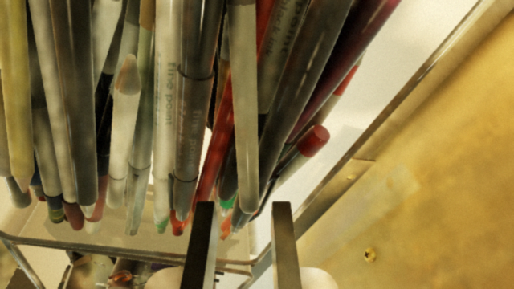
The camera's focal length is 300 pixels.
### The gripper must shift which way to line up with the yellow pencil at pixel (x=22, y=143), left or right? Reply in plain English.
Confirmed: left.

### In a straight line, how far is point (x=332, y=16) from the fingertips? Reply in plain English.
I estimate 8cm.

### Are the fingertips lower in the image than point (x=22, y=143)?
Yes.

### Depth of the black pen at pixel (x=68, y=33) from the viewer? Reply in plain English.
Roughly 9cm from the viewpoint.

